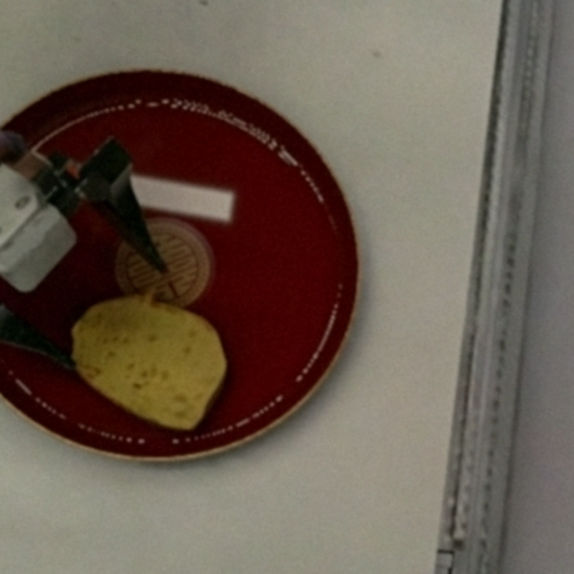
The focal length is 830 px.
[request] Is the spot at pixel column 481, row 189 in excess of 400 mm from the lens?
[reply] yes
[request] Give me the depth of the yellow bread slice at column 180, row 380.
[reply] ~611 mm
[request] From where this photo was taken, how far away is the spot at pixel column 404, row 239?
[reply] ~687 mm
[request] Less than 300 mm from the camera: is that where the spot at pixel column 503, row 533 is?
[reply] no
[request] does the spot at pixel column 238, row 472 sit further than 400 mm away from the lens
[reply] yes
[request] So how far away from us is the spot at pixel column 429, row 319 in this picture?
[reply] ~670 mm
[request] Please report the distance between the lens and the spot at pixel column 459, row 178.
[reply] ~706 mm
